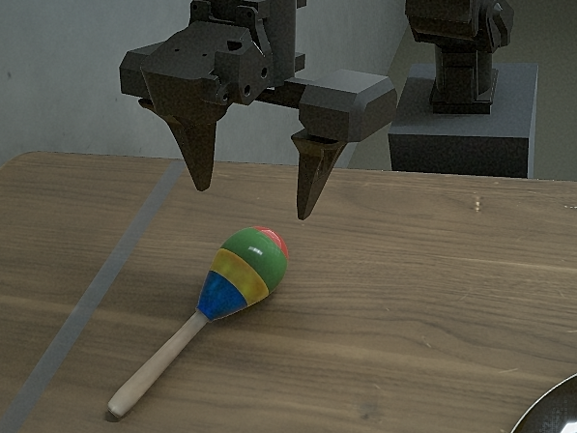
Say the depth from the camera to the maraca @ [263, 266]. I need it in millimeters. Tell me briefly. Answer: Maybe 576 millimeters.
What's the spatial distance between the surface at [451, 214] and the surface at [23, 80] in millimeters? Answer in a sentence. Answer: My estimate is 540 millimeters.
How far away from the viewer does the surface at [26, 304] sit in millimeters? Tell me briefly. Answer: Close to 659 millimeters.
